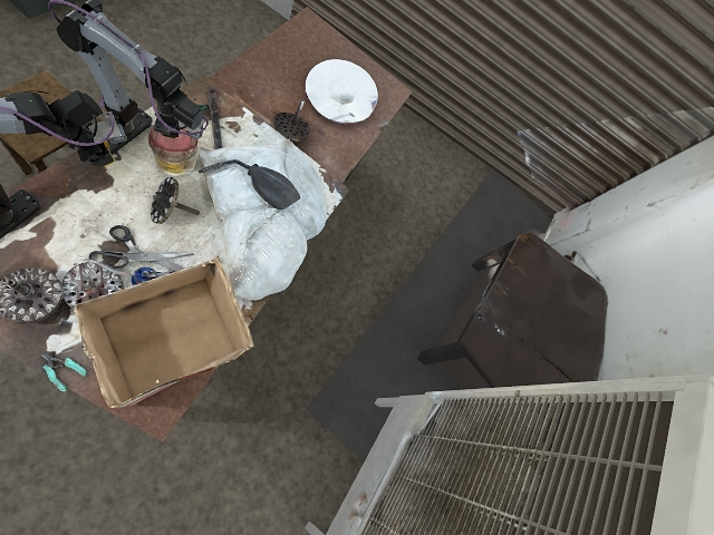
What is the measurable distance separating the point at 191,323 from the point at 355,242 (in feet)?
4.693

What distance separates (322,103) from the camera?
1.723m

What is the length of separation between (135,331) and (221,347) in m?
0.255

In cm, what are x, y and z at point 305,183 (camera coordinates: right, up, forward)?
(-19.0, 31.1, 145.3)

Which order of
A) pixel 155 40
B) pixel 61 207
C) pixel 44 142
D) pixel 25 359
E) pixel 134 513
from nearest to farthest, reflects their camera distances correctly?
pixel 25 359, pixel 61 207, pixel 44 142, pixel 134 513, pixel 155 40

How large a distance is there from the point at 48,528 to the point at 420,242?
2.382 meters

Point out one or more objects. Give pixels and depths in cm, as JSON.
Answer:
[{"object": "scissors", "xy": [136, 255], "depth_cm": 122.9}, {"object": "dark round disc", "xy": [291, 123], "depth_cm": 160.4}, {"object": "white round disc", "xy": [343, 79], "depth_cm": 178.7}, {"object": "cardboard box", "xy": [128, 352], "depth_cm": 113.8}, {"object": "segmented disc", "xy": [162, 197], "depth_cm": 124.4}]

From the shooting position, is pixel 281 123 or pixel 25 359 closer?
pixel 25 359

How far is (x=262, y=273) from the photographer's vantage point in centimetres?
128.8

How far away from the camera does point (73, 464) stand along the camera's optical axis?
5.454 feet

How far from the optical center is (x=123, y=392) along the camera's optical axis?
1.049 metres

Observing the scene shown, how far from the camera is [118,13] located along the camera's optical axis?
2.434 meters

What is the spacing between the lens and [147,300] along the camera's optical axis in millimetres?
1202

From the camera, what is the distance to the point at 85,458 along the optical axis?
168.4 centimetres

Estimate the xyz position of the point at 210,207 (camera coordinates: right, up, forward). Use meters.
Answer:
(-0.516, 0.211, 1.377)

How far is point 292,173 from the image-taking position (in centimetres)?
142.0

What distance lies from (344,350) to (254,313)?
1.037m

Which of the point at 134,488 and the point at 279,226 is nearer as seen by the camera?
the point at 279,226
